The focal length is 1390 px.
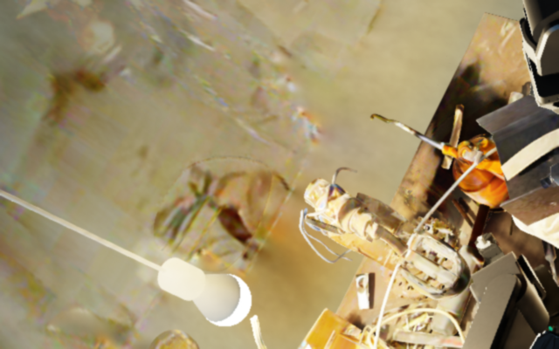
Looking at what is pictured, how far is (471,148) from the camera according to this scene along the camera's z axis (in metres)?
1.84

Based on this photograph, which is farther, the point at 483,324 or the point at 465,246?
the point at 465,246

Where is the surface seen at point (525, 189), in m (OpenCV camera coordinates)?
(0.286, 0.018, 1.618)

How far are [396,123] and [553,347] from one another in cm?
84.2

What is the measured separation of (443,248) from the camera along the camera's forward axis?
1777mm

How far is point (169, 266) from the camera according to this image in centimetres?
150.6

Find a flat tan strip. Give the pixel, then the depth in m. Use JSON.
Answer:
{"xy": [547, 142], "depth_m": 1.589}

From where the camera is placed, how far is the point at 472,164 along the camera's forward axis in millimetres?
1849

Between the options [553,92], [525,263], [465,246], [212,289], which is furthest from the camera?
[465,246]

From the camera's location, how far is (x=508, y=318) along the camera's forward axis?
157.0cm

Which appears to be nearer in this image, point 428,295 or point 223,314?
point 223,314

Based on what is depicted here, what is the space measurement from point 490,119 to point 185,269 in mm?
408

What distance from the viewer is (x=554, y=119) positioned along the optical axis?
1629 millimetres

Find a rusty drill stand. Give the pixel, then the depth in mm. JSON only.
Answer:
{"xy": [347, 219], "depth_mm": 1747}

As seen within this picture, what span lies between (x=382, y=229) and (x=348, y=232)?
0.05 metres

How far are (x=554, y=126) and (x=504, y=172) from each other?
79mm

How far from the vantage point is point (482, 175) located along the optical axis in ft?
6.14

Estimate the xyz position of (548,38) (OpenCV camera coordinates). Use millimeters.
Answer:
(262, -132, 1352)

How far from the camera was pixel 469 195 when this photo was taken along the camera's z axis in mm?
1908
